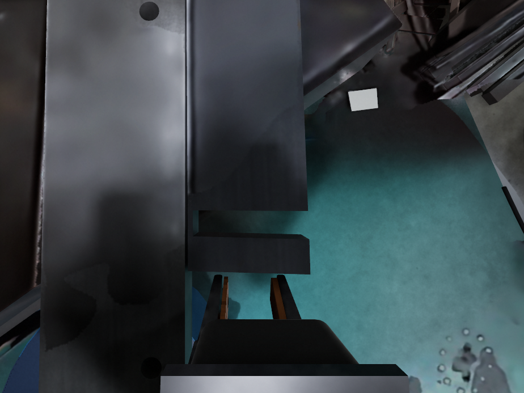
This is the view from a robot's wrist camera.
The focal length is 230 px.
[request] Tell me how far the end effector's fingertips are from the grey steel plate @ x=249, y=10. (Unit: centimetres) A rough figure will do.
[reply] 14 centimetres.
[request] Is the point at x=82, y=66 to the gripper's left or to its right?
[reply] Left.
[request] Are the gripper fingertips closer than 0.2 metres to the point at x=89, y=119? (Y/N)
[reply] Y.
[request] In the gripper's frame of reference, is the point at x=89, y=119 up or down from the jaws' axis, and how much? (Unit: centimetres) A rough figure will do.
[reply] Up: 8 centimetres.
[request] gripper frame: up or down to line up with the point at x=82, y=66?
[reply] Up.
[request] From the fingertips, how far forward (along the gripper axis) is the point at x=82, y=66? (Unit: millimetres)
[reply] 24 millimetres.
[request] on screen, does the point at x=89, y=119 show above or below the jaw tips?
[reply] Above.
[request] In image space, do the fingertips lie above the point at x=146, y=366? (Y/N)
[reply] Y.
